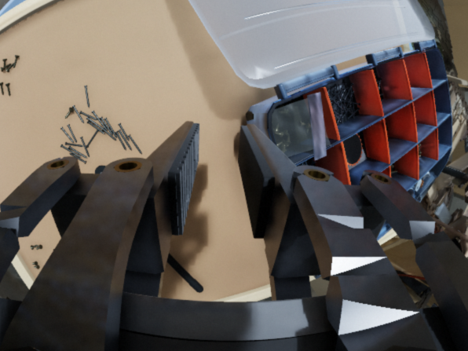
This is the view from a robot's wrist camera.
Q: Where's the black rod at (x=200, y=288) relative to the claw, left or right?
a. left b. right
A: a
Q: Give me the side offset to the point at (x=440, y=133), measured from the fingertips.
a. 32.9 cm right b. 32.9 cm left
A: a
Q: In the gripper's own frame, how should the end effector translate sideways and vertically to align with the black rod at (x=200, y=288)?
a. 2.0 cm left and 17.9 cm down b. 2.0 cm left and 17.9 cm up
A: a
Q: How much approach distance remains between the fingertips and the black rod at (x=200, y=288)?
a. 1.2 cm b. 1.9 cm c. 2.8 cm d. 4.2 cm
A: d
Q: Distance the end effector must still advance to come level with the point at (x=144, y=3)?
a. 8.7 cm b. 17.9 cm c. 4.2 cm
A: a
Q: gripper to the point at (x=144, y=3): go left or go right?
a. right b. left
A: b
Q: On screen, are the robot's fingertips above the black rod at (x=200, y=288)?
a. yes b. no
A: a
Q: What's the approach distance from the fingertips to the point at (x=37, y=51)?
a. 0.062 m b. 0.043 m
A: a
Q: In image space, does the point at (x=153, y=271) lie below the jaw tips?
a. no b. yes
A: b
